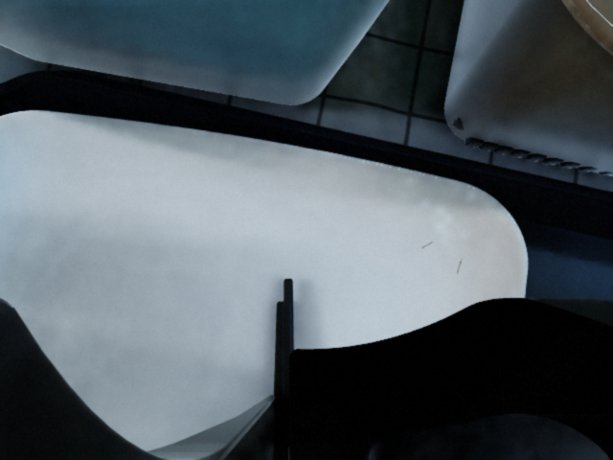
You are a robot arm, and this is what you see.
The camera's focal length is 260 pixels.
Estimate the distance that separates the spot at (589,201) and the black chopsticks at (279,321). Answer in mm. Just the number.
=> 154
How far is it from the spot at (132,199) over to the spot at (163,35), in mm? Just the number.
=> 67
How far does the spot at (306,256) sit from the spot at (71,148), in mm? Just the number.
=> 109
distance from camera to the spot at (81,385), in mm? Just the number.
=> 111
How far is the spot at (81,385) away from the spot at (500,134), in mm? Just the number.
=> 212
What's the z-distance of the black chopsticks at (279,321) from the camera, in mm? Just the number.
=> 108
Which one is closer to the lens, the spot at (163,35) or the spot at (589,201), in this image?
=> spot at (163,35)
